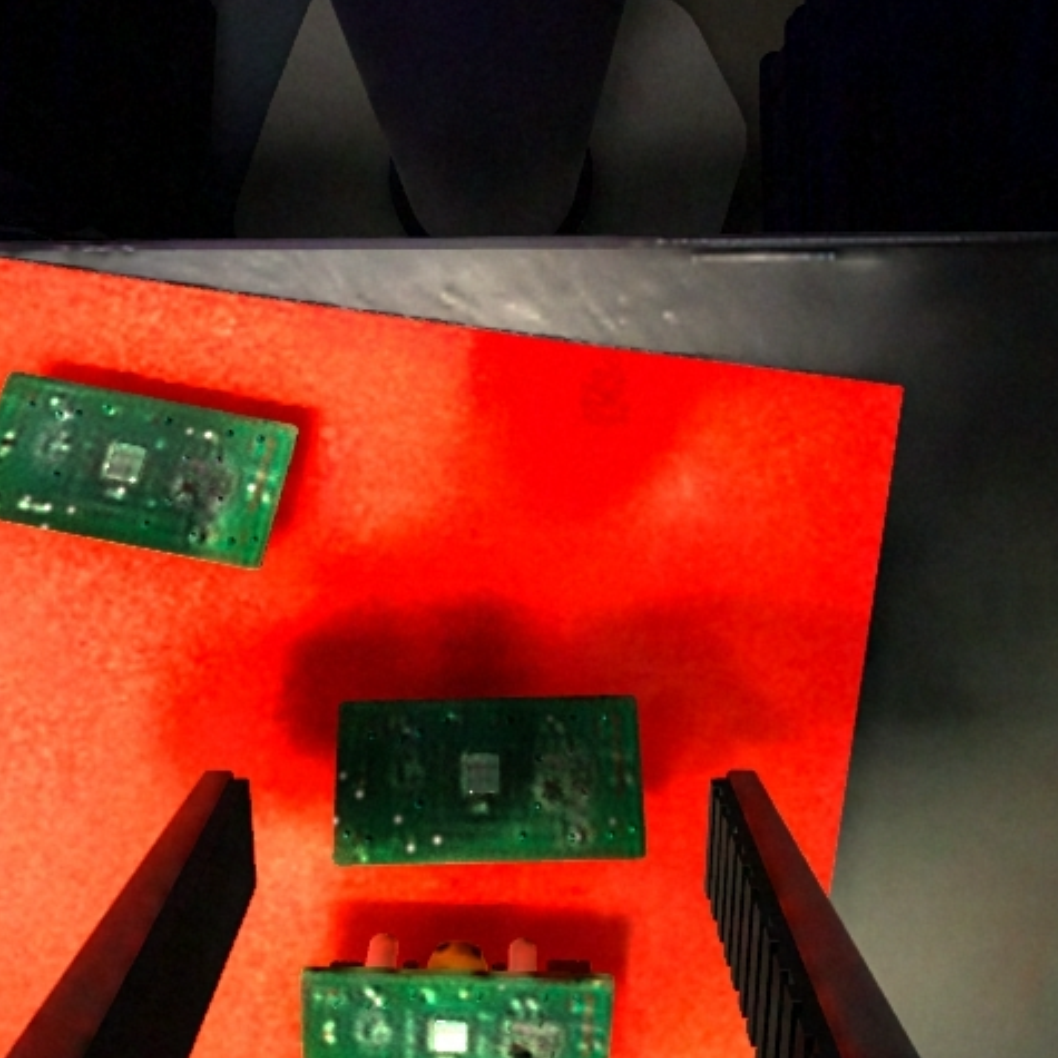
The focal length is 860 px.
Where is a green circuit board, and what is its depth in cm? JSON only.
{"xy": [417, 791], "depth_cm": 15.8}
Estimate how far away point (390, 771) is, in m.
0.159
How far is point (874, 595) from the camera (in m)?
0.178
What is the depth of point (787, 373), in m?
0.177
